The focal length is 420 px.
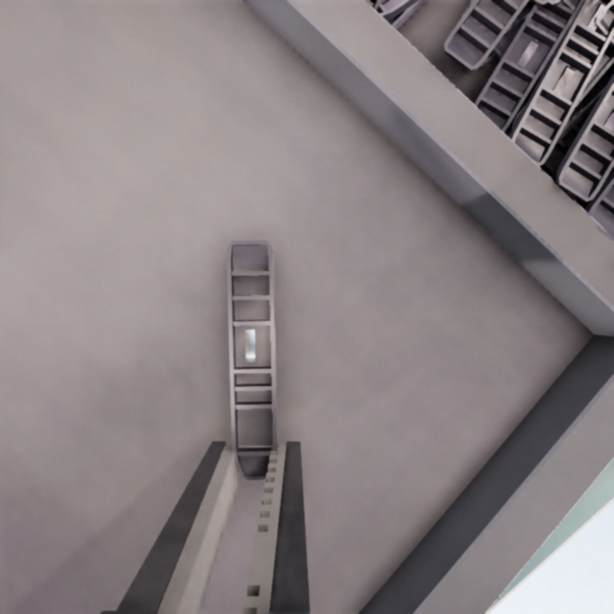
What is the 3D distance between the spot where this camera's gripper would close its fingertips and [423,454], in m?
0.055

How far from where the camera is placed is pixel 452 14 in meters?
0.132

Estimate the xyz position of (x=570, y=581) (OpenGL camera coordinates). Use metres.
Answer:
(0.574, -0.598, -0.916)

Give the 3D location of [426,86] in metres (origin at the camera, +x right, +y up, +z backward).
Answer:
(0.032, 0.059, -0.113)

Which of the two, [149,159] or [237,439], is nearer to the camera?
[237,439]

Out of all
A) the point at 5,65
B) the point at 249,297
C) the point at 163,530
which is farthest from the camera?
the point at 5,65

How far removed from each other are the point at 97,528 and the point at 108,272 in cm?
8.1

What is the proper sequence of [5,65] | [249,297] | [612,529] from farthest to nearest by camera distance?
[612,529], [5,65], [249,297]

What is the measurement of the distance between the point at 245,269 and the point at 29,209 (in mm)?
78

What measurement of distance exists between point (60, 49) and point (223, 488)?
0.455 feet

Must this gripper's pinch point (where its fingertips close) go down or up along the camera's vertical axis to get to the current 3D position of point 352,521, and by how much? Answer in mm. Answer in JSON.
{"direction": "down", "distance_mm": 26}

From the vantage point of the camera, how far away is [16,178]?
0.131 metres

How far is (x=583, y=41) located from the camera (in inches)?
4.66

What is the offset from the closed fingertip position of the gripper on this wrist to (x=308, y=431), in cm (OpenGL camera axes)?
(1.4, 0.2, -2.2)

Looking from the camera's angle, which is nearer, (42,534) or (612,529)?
(42,534)

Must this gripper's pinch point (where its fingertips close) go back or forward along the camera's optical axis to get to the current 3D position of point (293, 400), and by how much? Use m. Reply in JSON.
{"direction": "forward", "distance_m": 0.022}

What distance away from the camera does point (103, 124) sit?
13.1 centimetres

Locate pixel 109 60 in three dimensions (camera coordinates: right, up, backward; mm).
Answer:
(-61, 77, -131)

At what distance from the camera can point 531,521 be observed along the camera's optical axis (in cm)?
11.3

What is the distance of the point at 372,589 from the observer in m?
0.133

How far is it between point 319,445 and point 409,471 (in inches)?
1.17

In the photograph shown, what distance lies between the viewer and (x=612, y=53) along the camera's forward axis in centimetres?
12.4

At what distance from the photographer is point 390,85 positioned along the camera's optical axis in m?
0.112

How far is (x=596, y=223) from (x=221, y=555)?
14.7cm

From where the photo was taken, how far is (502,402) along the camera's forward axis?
13.3 cm

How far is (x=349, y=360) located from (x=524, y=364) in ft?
0.181

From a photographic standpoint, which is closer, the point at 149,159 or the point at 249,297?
the point at 249,297
